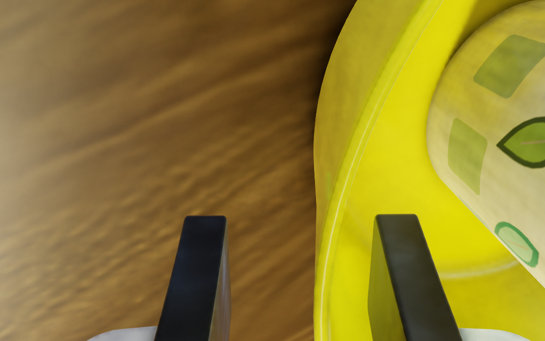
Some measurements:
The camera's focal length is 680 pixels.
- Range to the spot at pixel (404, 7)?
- around 10.3 centimetres
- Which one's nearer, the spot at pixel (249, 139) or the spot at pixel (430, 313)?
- the spot at pixel (430, 313)
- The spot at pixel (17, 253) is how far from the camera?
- around 16.1 centimetres
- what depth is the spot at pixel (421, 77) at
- around 17.5 centimetres
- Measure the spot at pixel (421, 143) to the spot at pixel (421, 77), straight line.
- around 2.0 centimetres
